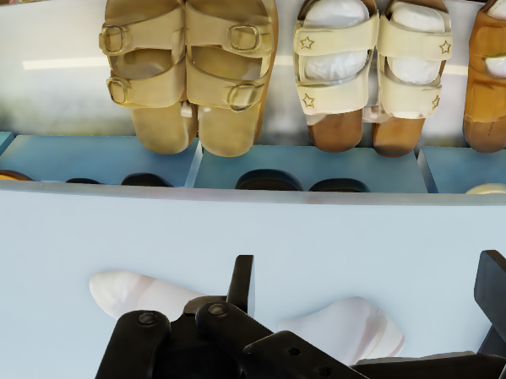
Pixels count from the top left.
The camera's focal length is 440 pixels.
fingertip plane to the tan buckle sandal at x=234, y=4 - 326 mm
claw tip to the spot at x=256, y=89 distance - 327 mm
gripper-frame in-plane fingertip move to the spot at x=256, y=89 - left 63 mm, up 49 mm
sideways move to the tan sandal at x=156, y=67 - left 186 mm
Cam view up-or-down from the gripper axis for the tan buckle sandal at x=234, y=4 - up
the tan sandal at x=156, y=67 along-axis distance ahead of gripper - 360 mm
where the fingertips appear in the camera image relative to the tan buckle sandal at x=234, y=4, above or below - below
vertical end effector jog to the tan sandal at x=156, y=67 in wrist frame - up 76 mm
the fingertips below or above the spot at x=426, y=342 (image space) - above
